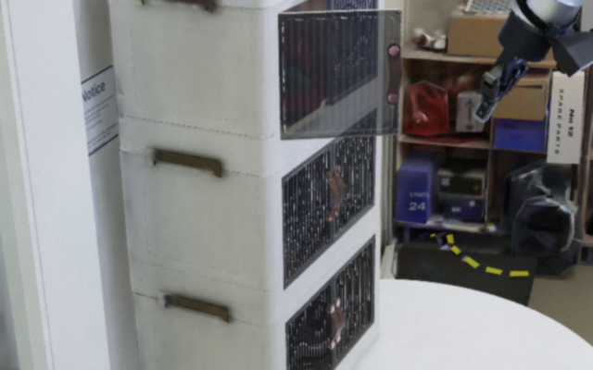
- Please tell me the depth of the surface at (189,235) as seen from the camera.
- From the lens, the surface at (189,235) is about 5.7 feet away.
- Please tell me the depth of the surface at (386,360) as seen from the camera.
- From the lens, the surface at (386,360) is about 7.0 feet away.
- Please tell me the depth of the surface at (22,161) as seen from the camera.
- From the lens, the surface at (22,161) is about 4.2 feet away.
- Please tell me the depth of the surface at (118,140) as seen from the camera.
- From the lens, the surface at (118,140) is about 6.0 feet away.
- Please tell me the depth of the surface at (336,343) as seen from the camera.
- From the lens, the surface at (336,343) is about 6.6 feet away.
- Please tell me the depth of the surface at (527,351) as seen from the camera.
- From the lens, the surface at (527,351) is about 7.1 feet away.
